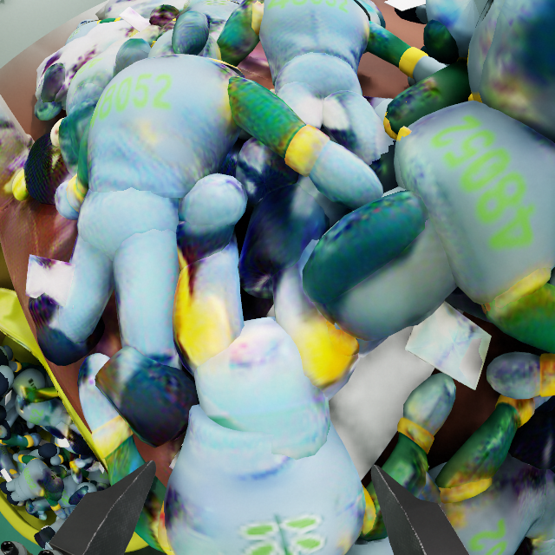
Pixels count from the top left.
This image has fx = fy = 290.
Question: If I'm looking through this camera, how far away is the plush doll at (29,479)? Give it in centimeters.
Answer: About 32.5 centimeters

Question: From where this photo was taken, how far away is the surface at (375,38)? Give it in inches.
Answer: About 6.6 inches

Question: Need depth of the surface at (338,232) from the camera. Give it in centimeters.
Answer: About 10.9 centimeters

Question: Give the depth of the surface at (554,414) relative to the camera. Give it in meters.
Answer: About 0.103 meters

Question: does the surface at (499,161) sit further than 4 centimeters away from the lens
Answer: Yep

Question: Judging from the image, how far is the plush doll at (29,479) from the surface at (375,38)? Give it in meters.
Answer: About 0.884 meters

